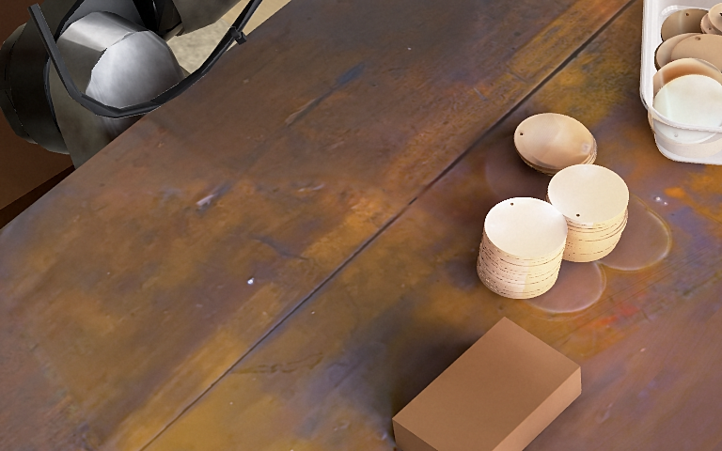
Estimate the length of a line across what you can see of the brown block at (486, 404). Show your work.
True size ≈ 6.2 cm
Endpoints: (450, 364), (525, 447)
Size in the image = √((525 − 450)² + (447 − 364)²) = 112 px
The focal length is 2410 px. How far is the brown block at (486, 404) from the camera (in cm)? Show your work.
Distance = focal length × true size / size in the image = 2410 × 6.2 / 112 = 133.4 cm
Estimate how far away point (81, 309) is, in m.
1.406
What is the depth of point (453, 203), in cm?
147.7
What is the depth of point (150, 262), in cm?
143.3
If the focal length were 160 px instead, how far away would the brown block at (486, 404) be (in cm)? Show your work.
Distance = focal length × true size / size in the image = 160 × 6.2 / 112 = 8.9 cm
